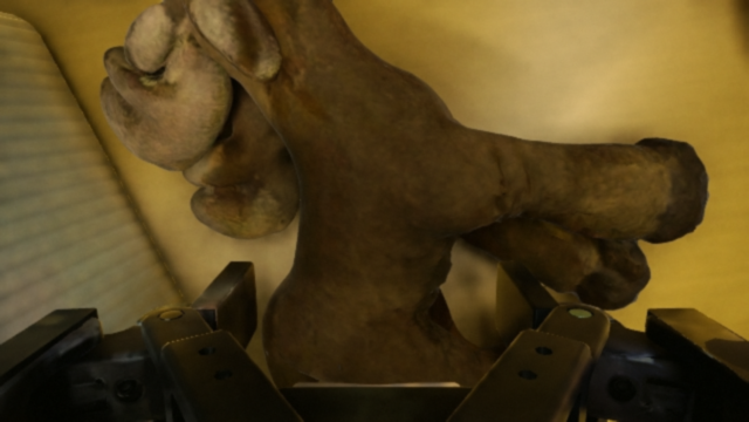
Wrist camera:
Quick one: depth of point (111, 229)?
[A] 0.186 m
[B] 0.407 m
[A]

Q: Based on the wrist camera image, which vertical direction must the end effector shift to point directly at point (413, 54)?
[A] up
[B] down
[A]

my fingertips and point (481, 258), less than 0.03 m apart?
[A] Yes
[B] No
[B]

Aligning with point (111, 229). Lateral correction? Vertical correction?
[A] left 0.098 m; up 0.012 m
[B] right 0.098 m; up 0.012 m
[A]

Is it a move to the right to line the TCP up with point (413, 54)?
[A] No
[B] Yes
[B]

How deep is point (413, 54) relative to the fingertips, in the gripper's pointing direction?
[A] 0.033 m
[B] 0.017 m
[A]

